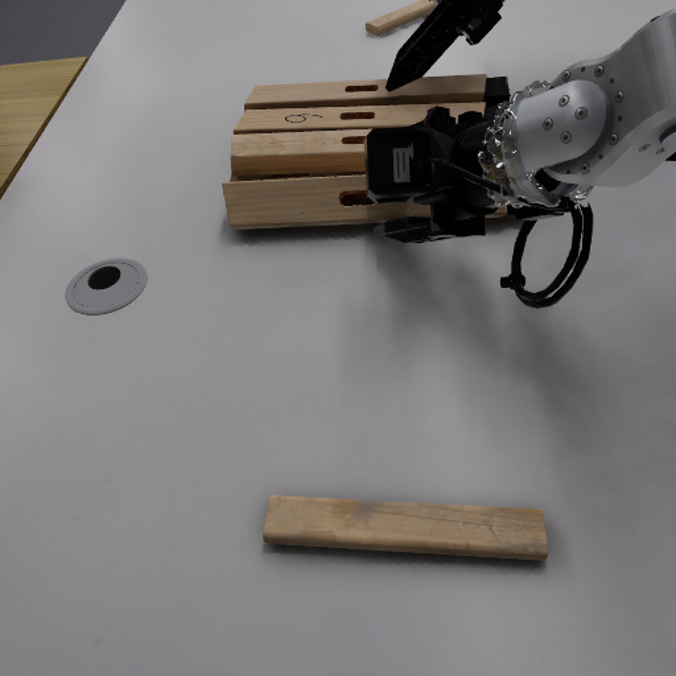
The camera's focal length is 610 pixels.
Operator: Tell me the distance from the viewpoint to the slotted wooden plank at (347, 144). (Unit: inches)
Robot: 19.2
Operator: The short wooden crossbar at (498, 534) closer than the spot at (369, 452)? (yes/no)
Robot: Yes.
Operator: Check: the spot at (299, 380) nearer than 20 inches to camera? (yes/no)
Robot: Yes.
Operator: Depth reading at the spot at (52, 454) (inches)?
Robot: 14.3
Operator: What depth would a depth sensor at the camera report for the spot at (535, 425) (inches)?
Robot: 13.7
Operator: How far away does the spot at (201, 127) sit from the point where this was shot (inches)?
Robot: 23.8
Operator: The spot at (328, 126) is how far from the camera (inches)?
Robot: 20.0
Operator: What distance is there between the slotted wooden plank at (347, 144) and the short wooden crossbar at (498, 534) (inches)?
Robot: 12.6
